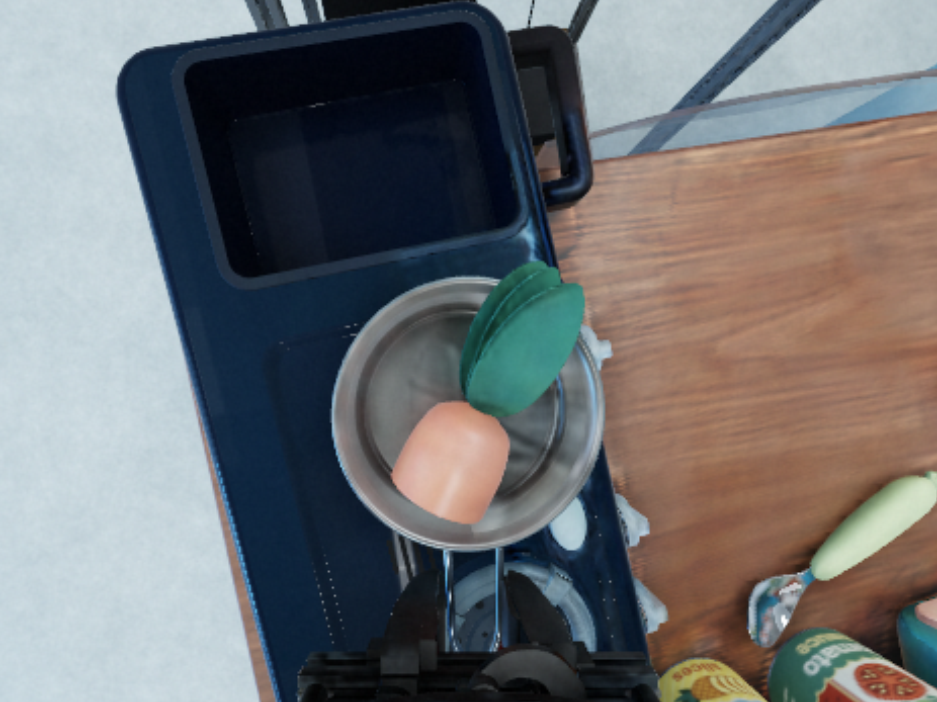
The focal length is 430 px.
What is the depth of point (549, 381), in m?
0.149
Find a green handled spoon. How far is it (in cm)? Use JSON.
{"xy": [897, 496], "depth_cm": 25.3}
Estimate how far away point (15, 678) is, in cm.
85.8
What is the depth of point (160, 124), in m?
0.180
